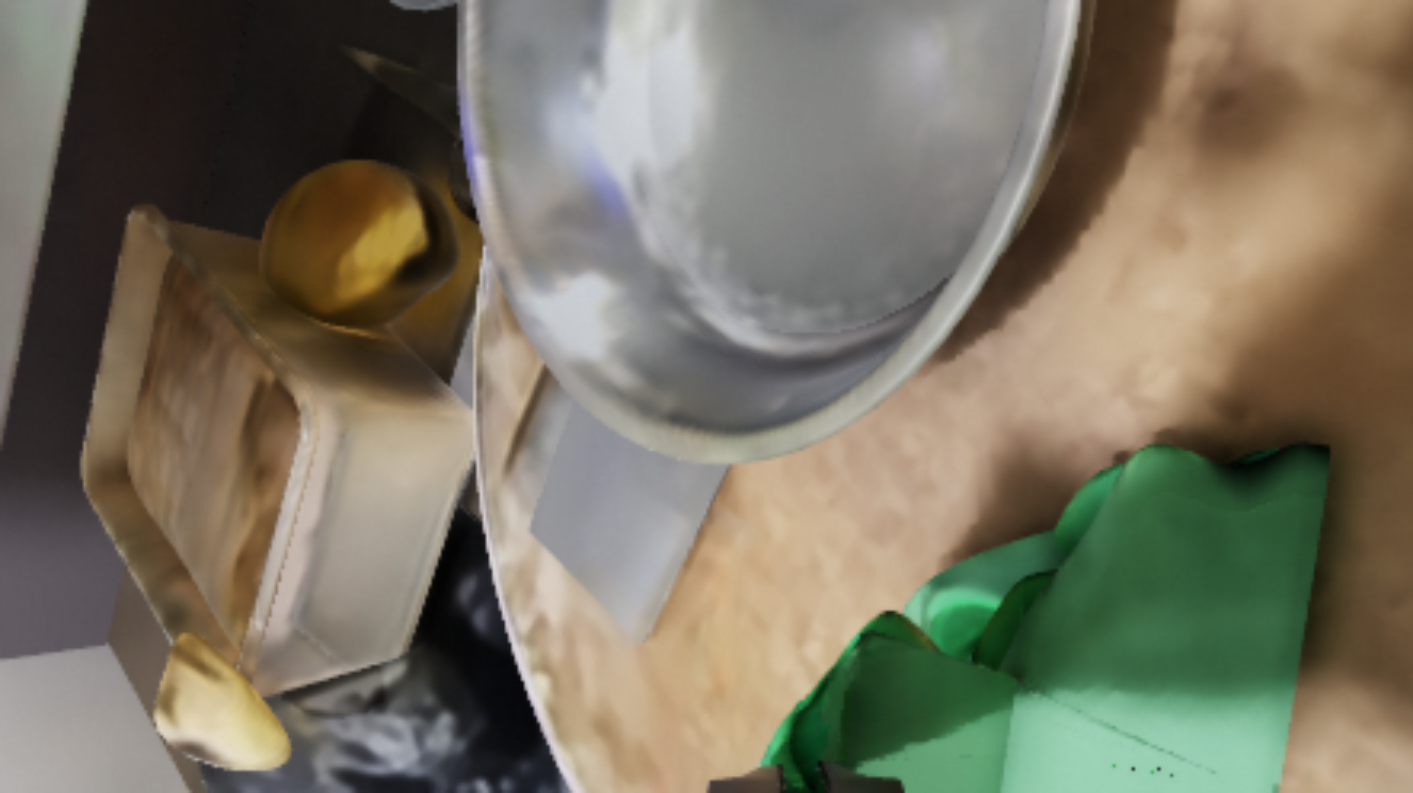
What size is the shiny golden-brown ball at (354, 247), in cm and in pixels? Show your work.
Actual size ≈ 8.5 cm
Edges: (294, 308), (421, 181)
Size in pixels = √((421 - 294)² + (308 - 181)²) = 180 px
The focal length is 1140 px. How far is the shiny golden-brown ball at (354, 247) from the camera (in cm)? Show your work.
Depth = focal length × actual size / size in pixels = 1140 × 8.5 / 180 = 53.8 cm
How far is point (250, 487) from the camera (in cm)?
50.6
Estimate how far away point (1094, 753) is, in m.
0.25
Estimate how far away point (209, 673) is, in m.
0.46
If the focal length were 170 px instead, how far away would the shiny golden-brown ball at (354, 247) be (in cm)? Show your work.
Depth = focal length × actual size / size in pixels = 170 × 8.5 / 180 = 8.0 cm
